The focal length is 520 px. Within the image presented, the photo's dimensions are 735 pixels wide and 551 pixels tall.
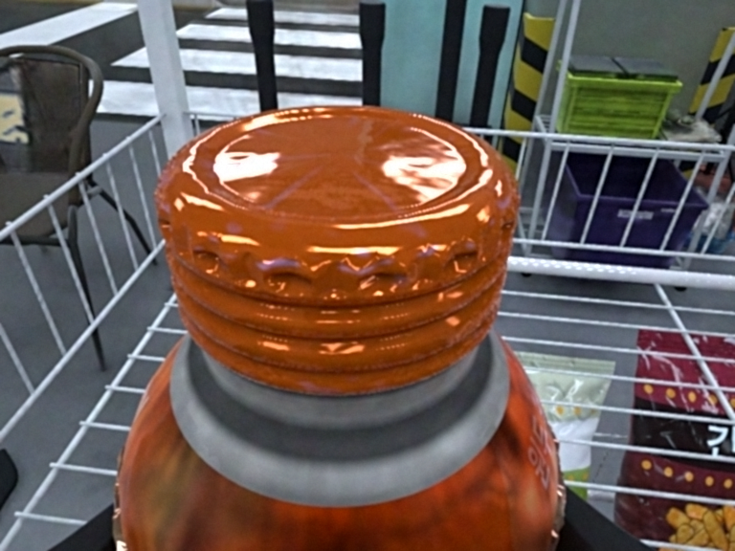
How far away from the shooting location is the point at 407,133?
0.06 meters

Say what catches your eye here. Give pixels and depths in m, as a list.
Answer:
- orange bottle cap [354, 262]: 0.040 m
- white wire rack [172, 98]: 0.324 m
- barrier post [495, 37]: 1.337 m

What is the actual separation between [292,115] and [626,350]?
0.30 m

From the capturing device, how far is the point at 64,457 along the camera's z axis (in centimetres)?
24.0

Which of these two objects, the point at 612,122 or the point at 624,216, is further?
the point at 612,122

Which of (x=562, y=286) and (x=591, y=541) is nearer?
(x=591, y=541)

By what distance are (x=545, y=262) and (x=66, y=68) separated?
159.9 cm

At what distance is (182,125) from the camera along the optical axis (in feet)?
1.10

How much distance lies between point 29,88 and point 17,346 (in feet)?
2.51

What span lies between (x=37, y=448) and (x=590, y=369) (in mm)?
1287

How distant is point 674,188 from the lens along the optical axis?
163.3 centimetres

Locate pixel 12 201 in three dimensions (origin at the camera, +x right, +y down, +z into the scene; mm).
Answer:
(-941, -197, 1374)

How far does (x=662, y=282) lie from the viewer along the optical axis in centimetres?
36.3

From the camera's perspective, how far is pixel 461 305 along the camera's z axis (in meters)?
0.05

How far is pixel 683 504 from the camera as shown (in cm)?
39.1

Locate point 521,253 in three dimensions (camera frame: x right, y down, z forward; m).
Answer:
(0.577, -0.081, 1.944)

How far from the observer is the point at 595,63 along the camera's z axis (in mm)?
1590
